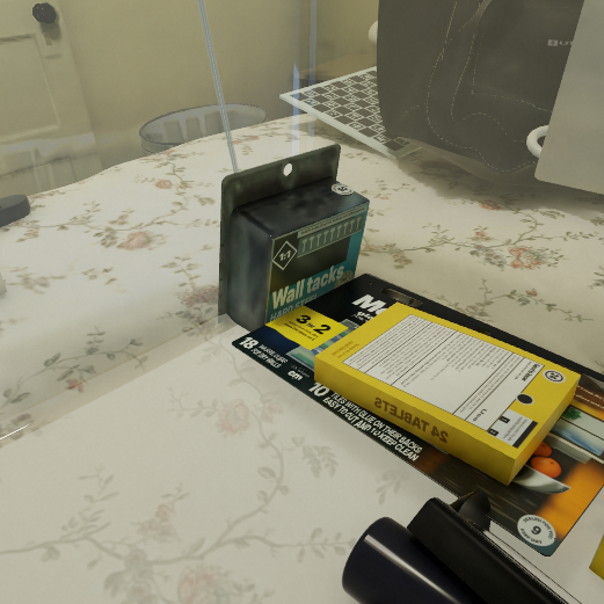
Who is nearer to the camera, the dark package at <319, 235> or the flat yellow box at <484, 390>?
The flat yellow box
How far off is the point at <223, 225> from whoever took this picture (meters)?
0.338 metres
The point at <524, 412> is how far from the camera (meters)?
0.256 metres
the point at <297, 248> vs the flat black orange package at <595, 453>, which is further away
The point at <297, 248>
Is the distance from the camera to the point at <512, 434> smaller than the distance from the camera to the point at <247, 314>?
Yes
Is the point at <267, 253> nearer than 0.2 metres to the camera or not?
No
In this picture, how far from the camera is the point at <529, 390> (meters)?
0.270 metres
